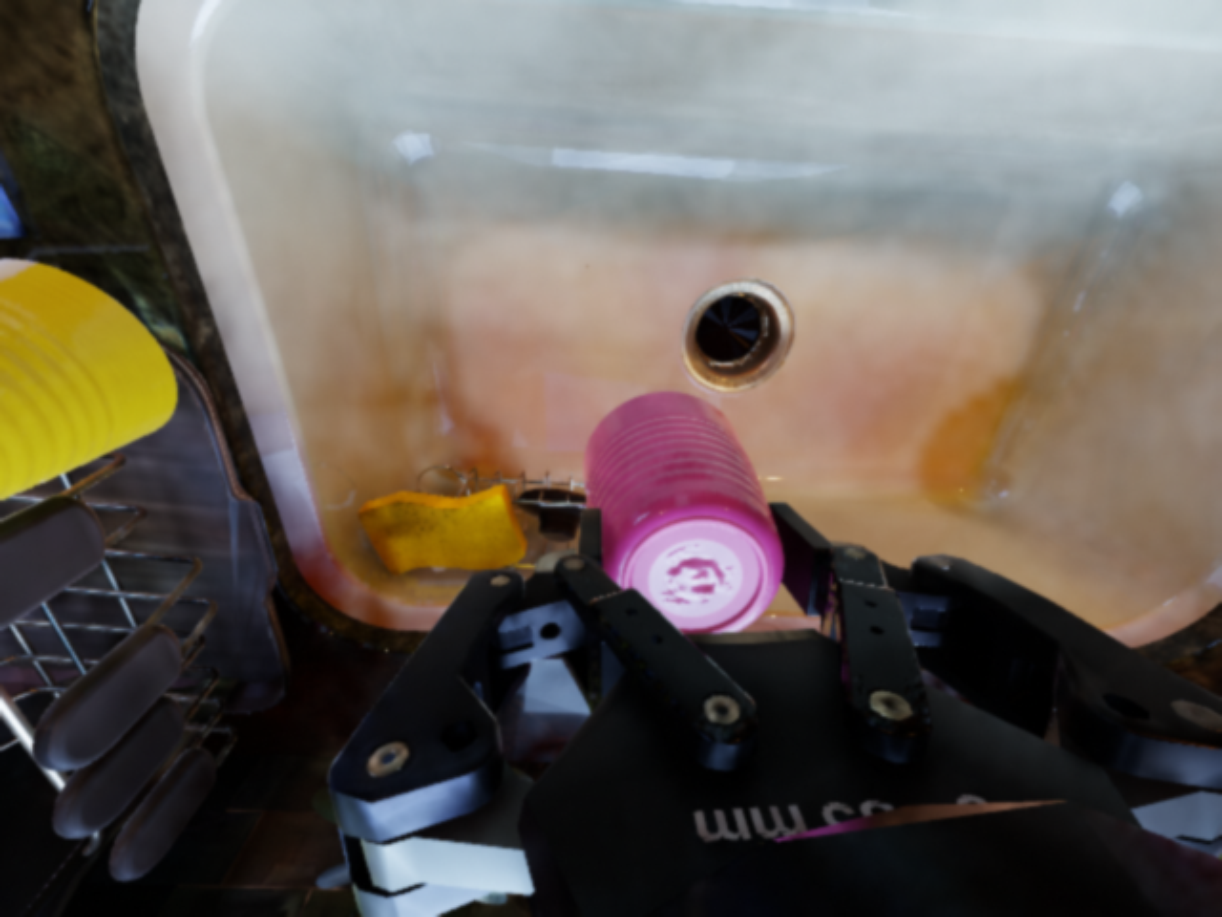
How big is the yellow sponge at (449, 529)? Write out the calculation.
Physical span: about 12.0 cm
Edge pixels: (368, 535), (519, 524)
Span in pixels = sqrt((519 - 368)^2 + (535 - 524)^2) = 151 px
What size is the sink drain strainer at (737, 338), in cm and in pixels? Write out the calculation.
Physical span: about 11.3 cm
Edge pixels: (737, 278), (737, 389)
Span in pixels = 389 - 278 = 111 px
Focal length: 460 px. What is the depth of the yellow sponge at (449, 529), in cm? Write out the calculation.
Distance = focal length * physical span / span in pixels = 460 * 12.0 / 151 = 36.6 cm
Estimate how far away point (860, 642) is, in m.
0.08
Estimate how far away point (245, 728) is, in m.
0.40
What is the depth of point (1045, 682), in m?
0.10
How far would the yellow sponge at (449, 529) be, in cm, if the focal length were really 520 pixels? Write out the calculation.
Distance = focal length * physical span / span in pixels = 520 * 12.0 / 151 = 41.3 cm
